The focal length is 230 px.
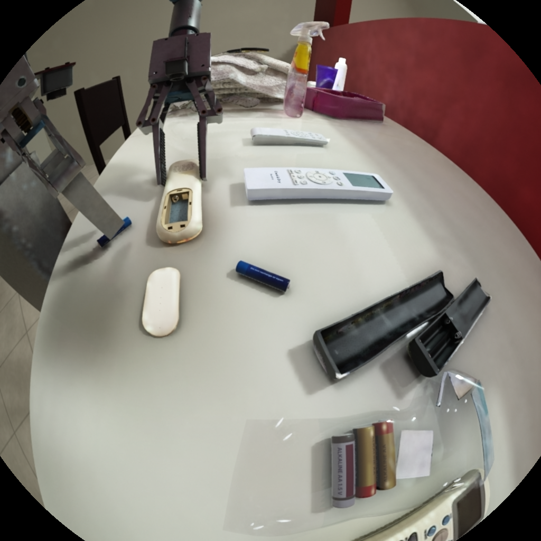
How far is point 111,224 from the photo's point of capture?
0.17 m

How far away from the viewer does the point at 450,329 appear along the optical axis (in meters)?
0.14

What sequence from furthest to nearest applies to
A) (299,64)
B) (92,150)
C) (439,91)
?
(92,150)
(439,91)
(299,64)

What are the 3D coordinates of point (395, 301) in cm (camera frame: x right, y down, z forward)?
(10.5, 2.6, 16.9)

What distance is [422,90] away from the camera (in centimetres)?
54.3

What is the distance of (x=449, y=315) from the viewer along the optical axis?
0.15 m

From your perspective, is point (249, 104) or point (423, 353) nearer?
point (423, 353)

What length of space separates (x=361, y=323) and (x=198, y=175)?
0.770ft

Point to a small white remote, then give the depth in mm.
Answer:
(265,133), 332 mm

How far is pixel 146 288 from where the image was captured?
0.16 m

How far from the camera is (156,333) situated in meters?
0.14

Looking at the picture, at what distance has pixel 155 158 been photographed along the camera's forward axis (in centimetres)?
21.7

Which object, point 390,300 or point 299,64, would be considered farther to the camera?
point 299,64

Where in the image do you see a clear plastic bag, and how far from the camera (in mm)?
[288, 483], 89 mm

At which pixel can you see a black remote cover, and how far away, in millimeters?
[343, 340], 149 millimeters

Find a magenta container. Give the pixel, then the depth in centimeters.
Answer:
(319, 100), 50.9 centimeters

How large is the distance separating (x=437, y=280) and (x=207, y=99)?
34.9cm

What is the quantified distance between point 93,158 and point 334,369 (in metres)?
1.11

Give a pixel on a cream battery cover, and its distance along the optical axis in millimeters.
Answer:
(164, 315), 148 millimeters

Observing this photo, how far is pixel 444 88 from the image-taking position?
1.444 ft

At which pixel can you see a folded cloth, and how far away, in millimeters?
(242, 75), 419 millimeters

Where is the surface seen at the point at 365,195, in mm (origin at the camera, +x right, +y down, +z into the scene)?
(117, -93, 251)

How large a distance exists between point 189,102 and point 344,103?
1.504 ft
